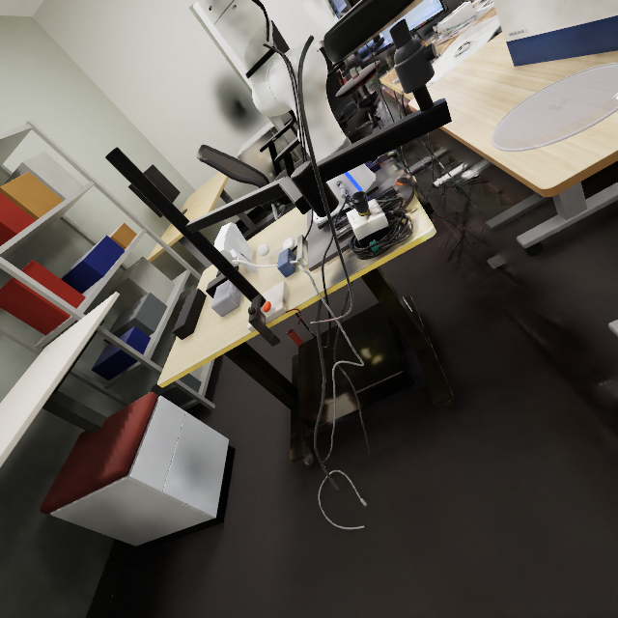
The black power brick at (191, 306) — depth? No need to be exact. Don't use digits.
One hundred twenty-seven centimetres.
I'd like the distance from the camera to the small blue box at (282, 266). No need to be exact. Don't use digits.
One hundred four centimetres.
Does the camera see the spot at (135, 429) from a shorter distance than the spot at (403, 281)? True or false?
True.
